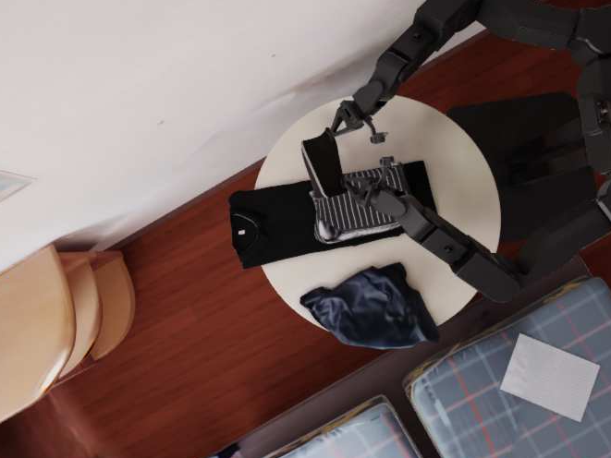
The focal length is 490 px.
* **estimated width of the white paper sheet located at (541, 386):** 0.7 feet
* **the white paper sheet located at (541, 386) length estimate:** 1.0 feet
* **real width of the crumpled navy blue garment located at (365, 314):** 1.0 feet
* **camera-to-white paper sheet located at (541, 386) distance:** 5.7 feet
